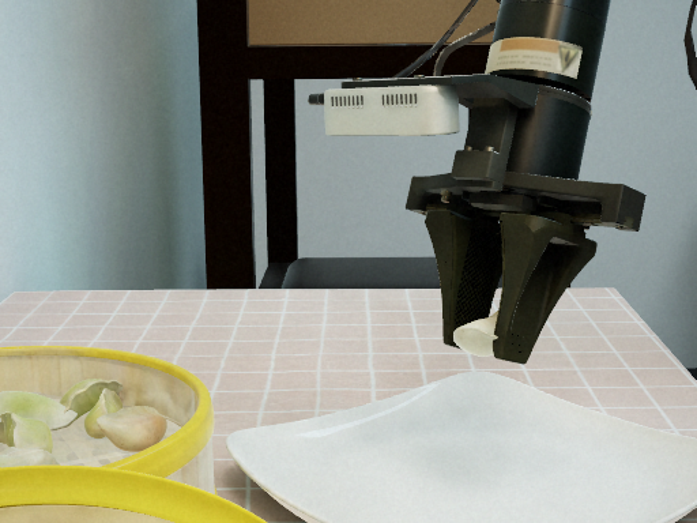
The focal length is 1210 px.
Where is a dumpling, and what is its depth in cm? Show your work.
Location: (470, 342)
Opposite edges: (453, 333), (494, 333)
Apparent size = 494 - 453 = 41 px
Real size: about 2.1 cm
Distance from the camera = focal length * real size / apparent size = 1210 * 2.1 / 41 = 62.0 cm
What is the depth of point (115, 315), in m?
1.12
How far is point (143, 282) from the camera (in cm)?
191.9
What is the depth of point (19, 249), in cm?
124.8
